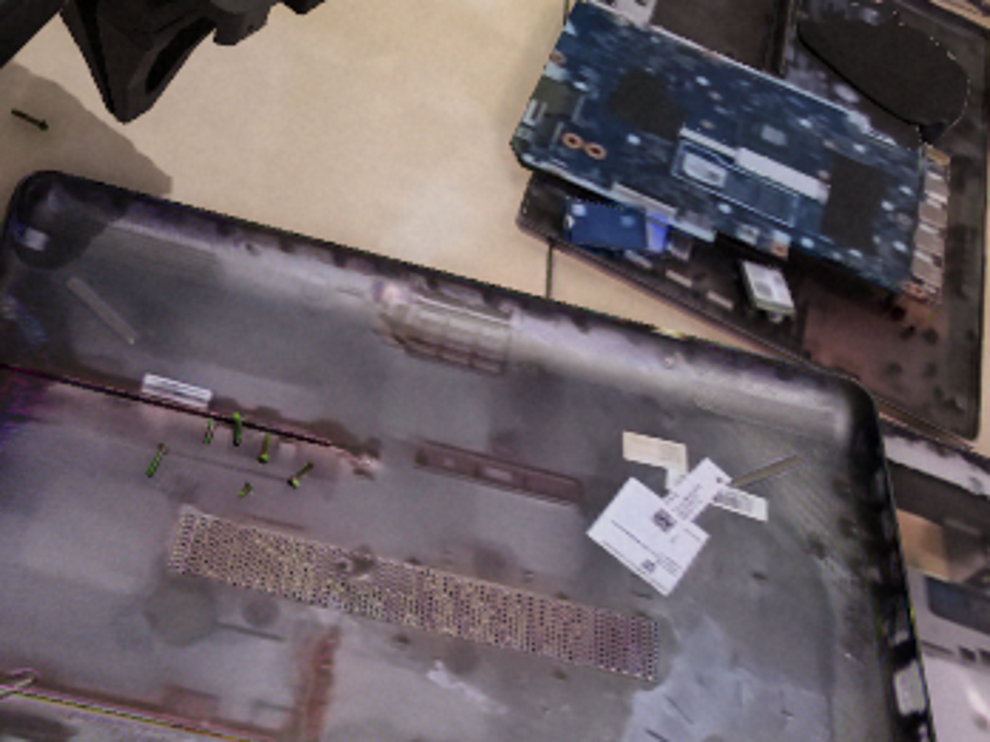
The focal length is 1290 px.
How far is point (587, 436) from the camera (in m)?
0.475
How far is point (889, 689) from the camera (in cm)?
43.7
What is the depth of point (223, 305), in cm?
47.1
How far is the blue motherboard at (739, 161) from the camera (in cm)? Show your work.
True size ~ 20.1 cm
Edges: (541, 74), (944, 251)
Apparent size = sqrt((944 - 541)**2 + (251 - 74)**2) = 440 px
Distance = focal length * true size / apparent size = 1290 * 20.1 / 440 = 58.9 cm
